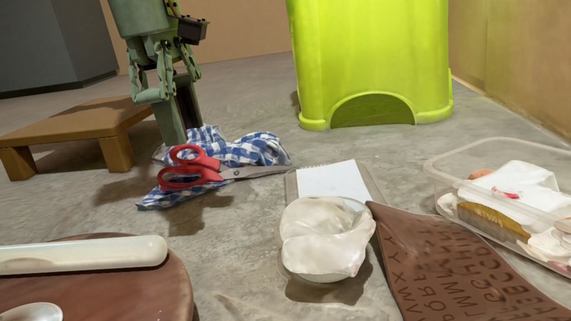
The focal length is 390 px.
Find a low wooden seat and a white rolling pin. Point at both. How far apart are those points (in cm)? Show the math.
Low wooden seat: at (117, 149), depth ≈ 72.0 cm
White rolling pin: at (149, 252), depth ≈ 33.2 cm
Difference across the image ≈ 21.6 cm
Depth difference = 72.0 - 33.2 = 38.8 cm
Total distance = √(difference across the image² + depth difference²) = √(21.6² + 38.8²) = 44.4 cm
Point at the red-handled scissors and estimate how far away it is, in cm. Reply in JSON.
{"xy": [203, 159], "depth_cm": 62.8}
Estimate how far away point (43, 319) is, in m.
0.296
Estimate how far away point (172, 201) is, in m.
0.567
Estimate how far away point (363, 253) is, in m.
0.323
